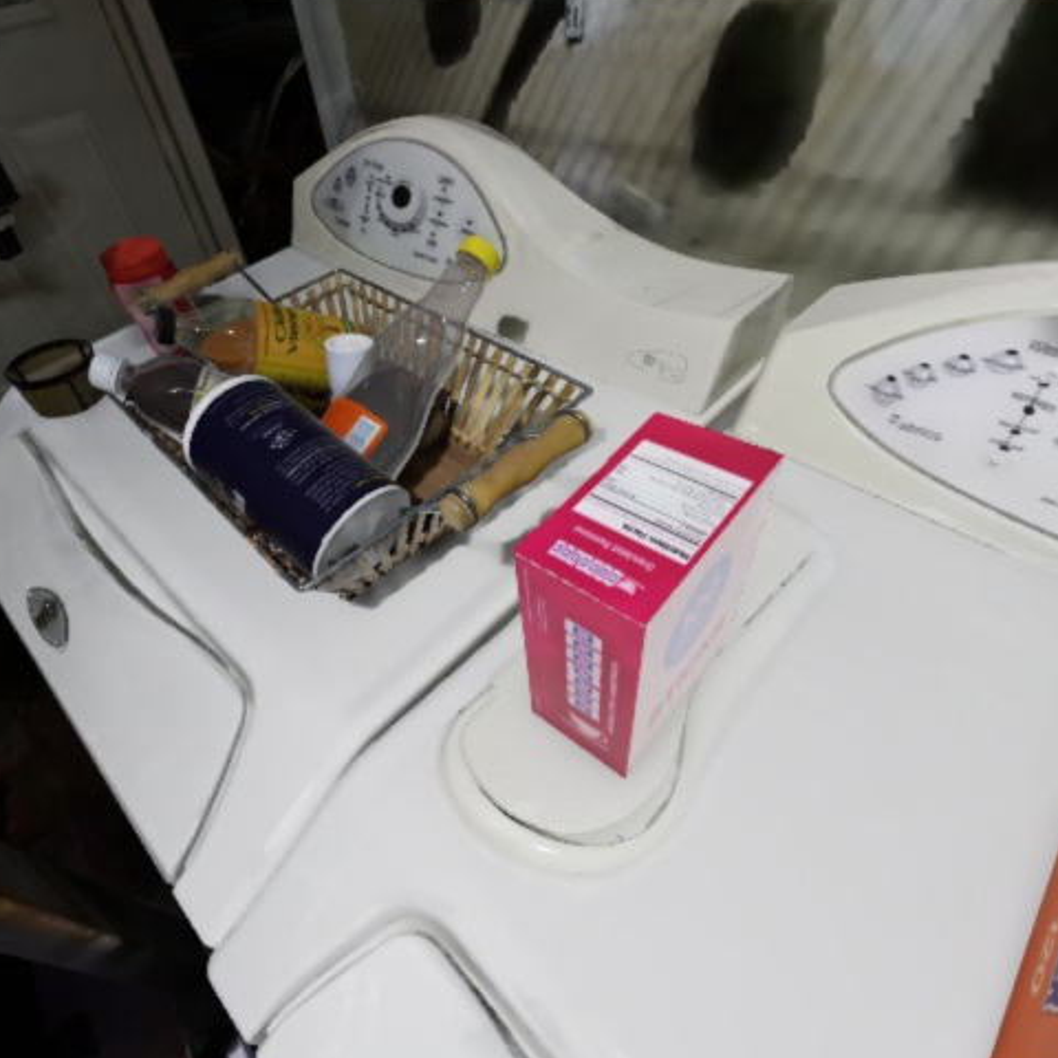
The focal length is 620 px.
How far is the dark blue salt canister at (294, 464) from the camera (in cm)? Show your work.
Physical size ≈ 8.1 cm
Opposite edges: (247, 518), (328, 427)
Size in the image = √((328 − 247)² + (518 − 427)²) = 122 px
Distance = focal length × physical size ÷ size in the image = 620 × 8.1 ÷ 122 = 41.2 cm
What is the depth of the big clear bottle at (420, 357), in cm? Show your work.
Physical size ≈ 6.2 cm
Opposite edges: (383, 333), (447, 376)
Size in the image = √((447 − 383)² + (376 − 333)²) = 77 px
Distance = focal length × physical size ÷ size in the image = 620 × 6.2 ÷ 77 = 49.9 cm
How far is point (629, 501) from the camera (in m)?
0.284
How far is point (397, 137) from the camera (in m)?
0.722
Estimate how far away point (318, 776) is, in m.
0.399
